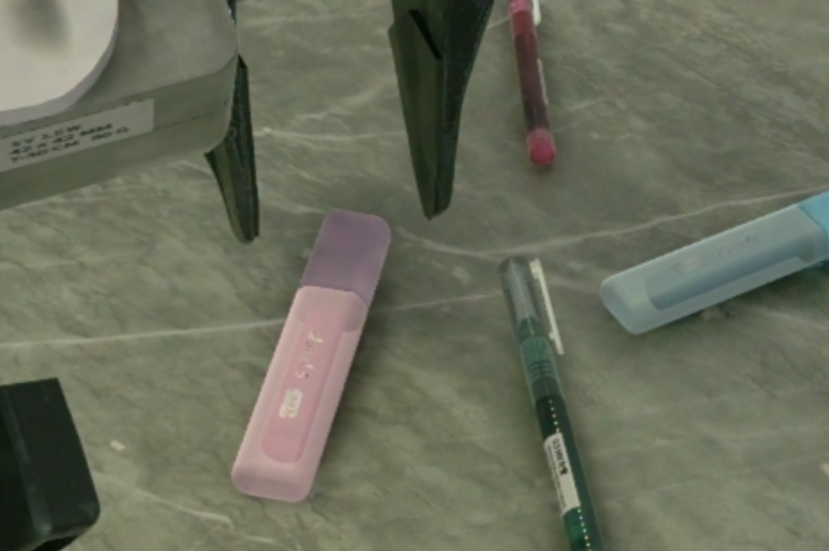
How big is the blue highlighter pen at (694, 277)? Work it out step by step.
Physical span ~ 8.1 cm
Opposite edges: (610, 311), (820, 227)
Apparent span = sqrt((820 - 610)**2 + (311 - 227)**2) = 226 px
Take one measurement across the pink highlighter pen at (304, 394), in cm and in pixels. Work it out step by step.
Physical span ~ 2.4 cm
Opposite edges: (265, 381), (338, 406)
Apparent span = sqrt((338 - 265)**2 + (406 - 381)**2) = 77 px
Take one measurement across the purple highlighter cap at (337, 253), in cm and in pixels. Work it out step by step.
Physical span ~ 2.4 cm
Opposite edges: (313, 246), (381, 267)
Apparent span = sqrt((381 - 313)**2 + (267 - 246)**2) = 71 px
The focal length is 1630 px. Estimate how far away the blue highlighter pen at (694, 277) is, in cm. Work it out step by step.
Depth = focal length * physical span / apparent span = 1630 * 8.1 / 226 = 58.4 cm
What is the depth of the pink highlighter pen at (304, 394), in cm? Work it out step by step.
Depth = focal length * physical span / apparent span = 1630 * 2.4 / 77 = 50.8 cm
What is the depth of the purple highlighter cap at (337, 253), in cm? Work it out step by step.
Depth = focal length * physical span / apparent span = 1630 * 2.4 / 71 = 55.1 cm
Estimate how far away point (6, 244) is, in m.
0.564
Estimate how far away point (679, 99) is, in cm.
64.6
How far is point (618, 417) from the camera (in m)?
0.516
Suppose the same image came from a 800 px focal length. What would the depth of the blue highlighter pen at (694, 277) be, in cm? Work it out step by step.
Depth = focal length * physical span / apparent span = 800 * 8.1 / 226 = 28.7 cm
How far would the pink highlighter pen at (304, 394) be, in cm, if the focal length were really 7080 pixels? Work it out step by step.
Depth = focal length * physical span / apparent span = 7080 * 2.4 / 77 = 220.7 cm
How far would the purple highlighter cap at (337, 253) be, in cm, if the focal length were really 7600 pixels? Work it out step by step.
Depth = focal length * physical span / apparent span = 7600 * 2.4 / 71 = 256.9 cm
